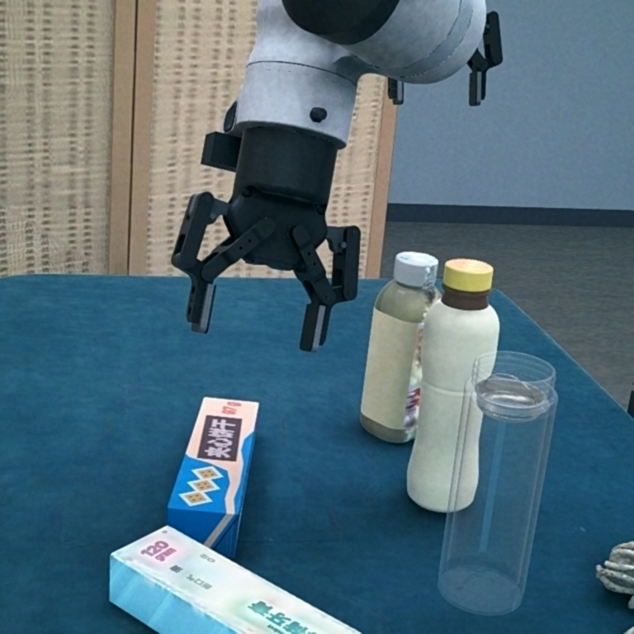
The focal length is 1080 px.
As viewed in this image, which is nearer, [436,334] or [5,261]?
[436,334]

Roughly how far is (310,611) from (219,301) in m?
0.726

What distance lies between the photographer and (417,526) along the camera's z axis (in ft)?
3.025

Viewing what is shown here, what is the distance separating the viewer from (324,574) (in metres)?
0.843

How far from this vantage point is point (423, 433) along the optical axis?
93.0 cm

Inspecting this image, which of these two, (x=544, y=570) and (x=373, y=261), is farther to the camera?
(x=373, y=261)

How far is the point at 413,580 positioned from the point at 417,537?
6.5cm

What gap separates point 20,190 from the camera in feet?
5.217

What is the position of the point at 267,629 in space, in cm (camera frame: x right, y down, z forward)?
(-3.2, 20.5, 70.7)

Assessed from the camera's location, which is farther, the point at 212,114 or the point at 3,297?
the point at 212,114

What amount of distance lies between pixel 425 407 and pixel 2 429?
40.7 cm

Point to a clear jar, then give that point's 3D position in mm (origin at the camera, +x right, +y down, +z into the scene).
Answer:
[499, 531], at (132, 156, 782)

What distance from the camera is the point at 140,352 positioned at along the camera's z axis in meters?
1.228

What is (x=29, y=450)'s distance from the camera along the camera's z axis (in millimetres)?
992

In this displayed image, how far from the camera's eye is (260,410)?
111.1 centimetres

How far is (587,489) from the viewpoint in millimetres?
1009

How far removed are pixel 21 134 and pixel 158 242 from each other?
277 millimetres

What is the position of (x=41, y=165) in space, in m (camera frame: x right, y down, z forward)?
(-0.407, -0.224, 1.592)
